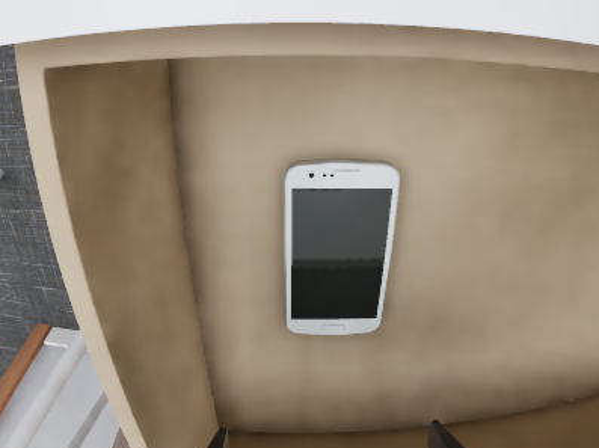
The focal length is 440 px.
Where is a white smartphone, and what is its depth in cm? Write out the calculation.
Location: (331, 216)
Edge pixels: (283, 246), (391, 246)
Size in pixels = 391 − 283 = 108 px
Real size ≈ 6.7 cm
Depth = focal length × real size / size in pixels = 440 × 6.7 / 108 = 27.3 cm
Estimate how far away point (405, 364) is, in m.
0.315
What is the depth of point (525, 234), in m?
0.270
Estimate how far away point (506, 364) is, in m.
0.318
